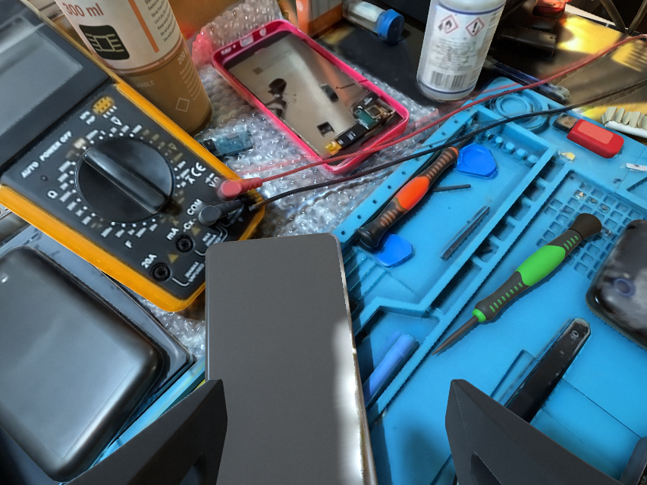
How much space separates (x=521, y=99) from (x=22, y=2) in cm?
31.1

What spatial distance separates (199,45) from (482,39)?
219 mm

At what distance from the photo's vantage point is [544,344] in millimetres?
193

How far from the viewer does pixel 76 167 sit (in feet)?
0.583

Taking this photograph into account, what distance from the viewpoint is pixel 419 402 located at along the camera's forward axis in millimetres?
184

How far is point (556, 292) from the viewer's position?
0.205 m

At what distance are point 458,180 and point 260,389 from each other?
182mm

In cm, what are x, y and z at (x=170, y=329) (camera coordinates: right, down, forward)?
(-9.0, 5.1, 20.9)

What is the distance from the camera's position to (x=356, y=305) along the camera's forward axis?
0.201 metres

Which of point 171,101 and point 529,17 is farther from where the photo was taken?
point 529,17

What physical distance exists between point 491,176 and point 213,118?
8.36 inches

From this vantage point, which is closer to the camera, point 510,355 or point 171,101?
point 510,355

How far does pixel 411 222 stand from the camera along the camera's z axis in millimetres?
231

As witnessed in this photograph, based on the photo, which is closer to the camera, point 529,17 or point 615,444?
point 615,444

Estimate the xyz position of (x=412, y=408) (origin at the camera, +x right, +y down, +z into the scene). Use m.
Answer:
(0.046, 0.085, 0.183)

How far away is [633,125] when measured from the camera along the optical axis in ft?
0.807

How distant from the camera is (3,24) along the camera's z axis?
0.172m

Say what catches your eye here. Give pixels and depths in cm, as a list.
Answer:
- dark grey phone (33, 339): 19.1 cm
- white solvent bottle (447, 64): 25.1 cm
- blue pick (399, 250): 22.0 cm
